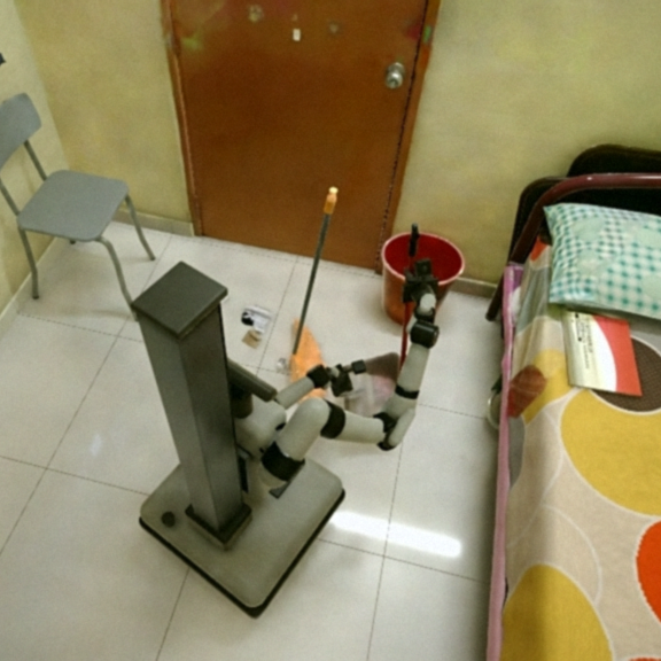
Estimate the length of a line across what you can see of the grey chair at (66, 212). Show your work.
True size ≈ 45.2 cm
Endpoints: (18, 233), (128, 186)
Size in the image = √((128 - 18)² + (233 - 186)²) = 120 px
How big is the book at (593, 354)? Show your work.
True size ≈ 20.7 cm
Endpoints: (564, 358), (633, 350)
Size in the image = √((633 - 564)² + (358 - 350)²) = 69 px
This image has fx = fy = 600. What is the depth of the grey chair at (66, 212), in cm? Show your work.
Depth = focal length × true size / size in the image = 600 × 45.2 / 120 = 226.0 cm
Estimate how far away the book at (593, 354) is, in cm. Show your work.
Depth = focal length × true size / size in the image = 600 × 20.7 / 69 = 180.0 cm
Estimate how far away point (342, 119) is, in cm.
216.5
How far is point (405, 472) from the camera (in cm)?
214.6
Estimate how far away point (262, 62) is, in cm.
207.0
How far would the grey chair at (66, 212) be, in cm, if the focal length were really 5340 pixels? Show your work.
Depth = focal length × true size / size in the image = 5340 × 45.2 / 120 = 2011.4 cm
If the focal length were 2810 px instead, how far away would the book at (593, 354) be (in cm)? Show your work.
Depth = focal length × true size / size in the image = 2810 × 20.7 / 69 = 843.0 cm
